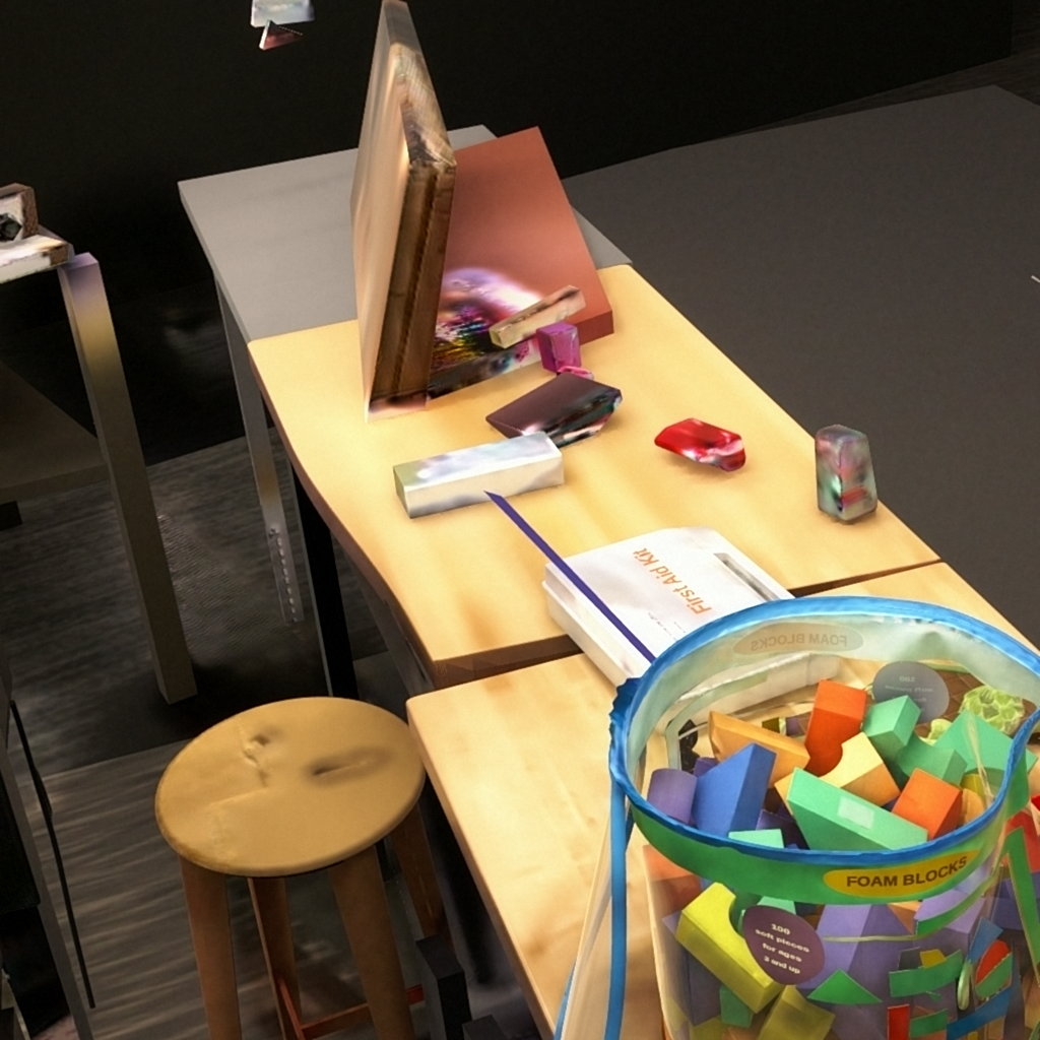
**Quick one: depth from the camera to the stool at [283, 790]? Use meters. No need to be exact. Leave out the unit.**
2.2

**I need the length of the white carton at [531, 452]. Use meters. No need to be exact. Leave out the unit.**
0.2

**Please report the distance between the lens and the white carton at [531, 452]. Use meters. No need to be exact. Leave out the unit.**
2.1

